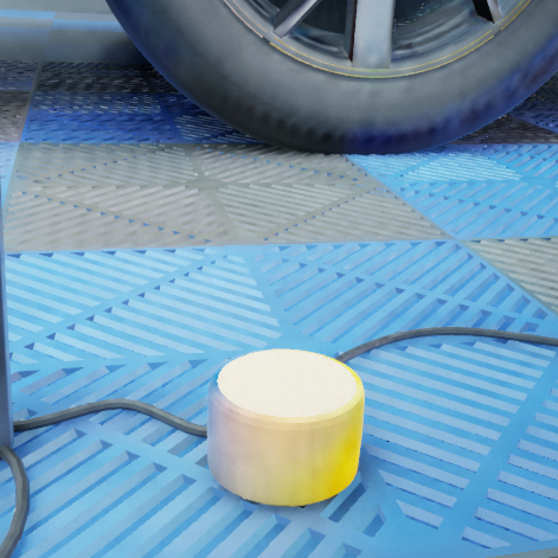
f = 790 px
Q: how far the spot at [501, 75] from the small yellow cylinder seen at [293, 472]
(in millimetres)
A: 800
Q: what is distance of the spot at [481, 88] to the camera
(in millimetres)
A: 1008
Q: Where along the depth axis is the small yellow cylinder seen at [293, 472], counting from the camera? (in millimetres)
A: 338
